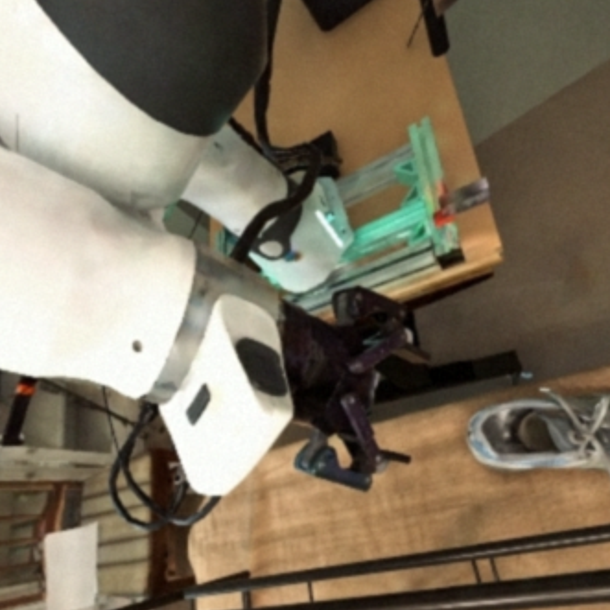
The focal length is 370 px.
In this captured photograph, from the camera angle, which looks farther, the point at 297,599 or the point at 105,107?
the point at 297,599

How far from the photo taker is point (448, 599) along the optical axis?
6.11 inches

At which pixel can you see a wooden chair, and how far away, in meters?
(135, 570), 1.044 meters

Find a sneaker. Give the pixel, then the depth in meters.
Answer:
(566, 439), 0.316 meters

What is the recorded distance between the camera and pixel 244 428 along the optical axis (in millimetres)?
143

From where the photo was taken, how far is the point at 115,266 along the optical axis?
16.5 centimetres

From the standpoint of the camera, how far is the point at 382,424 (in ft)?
1.74

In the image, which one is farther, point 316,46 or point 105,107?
point 316,46

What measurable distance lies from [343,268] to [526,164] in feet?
3.75

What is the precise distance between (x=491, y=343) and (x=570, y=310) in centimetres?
25.4

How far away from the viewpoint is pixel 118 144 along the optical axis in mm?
185

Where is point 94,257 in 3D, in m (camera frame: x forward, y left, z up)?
(0.160, 0.079, 0.010)

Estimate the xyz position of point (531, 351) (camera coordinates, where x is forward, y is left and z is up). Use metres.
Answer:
(1.132, -0.763, -0.193)

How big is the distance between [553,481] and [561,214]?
1203 millimetres

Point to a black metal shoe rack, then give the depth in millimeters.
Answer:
(494, 594), 146 millimeters

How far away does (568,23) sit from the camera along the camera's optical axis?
1.65 m

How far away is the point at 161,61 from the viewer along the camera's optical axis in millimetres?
160

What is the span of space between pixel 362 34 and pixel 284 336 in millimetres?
993

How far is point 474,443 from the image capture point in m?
0.38
